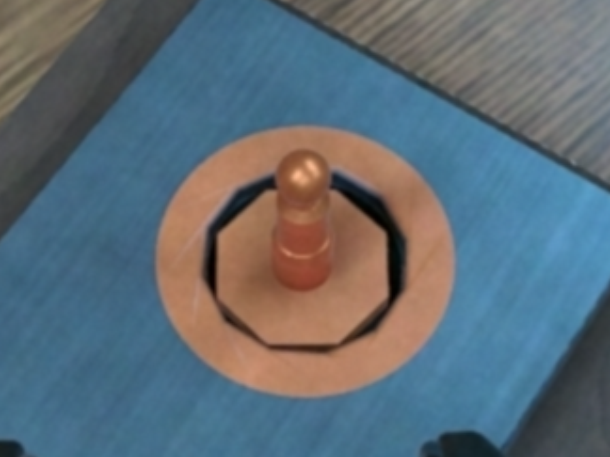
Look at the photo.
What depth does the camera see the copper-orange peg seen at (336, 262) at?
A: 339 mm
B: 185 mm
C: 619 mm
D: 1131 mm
B: 185 mm
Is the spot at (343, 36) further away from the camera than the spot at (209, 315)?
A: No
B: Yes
B: Yes
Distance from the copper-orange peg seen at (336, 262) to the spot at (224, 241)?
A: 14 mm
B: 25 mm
A: 14 mm
